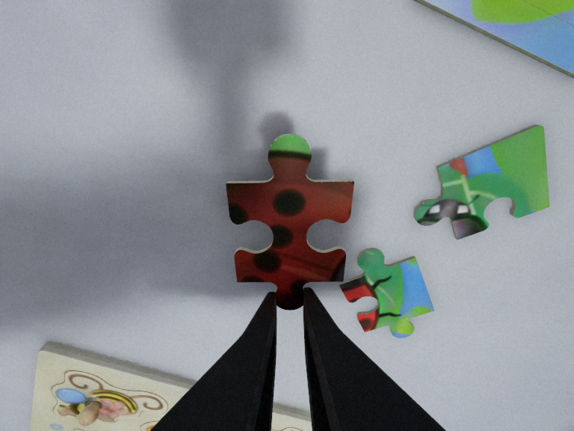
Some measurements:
I need to know: is the point at (297,209) over 20 centimetres from the camera? no
From this vantage point, how far off is the point at (309,196)? (Unit: cm) approx. 9.1 centimetres
Check which of the point at (519,215) and the point at (48,409) is farther from the camera. the point at (48,409)
camera to the point at (412,400) distance pls
(Unit: cm) approx. 5.2 centimetres
Please report the distance between the lens and the point at (500,40). (Unit: cm) approx. 9.7 centimetres
How far does the point at (329,328) lie from the point of view of this shot? (Unit: cm) approx. 7.8 centimetres
Give me the direct distance from the point at (412,400) to the point at (309,196). (Unit: cm) approx. 5.9 centimetres
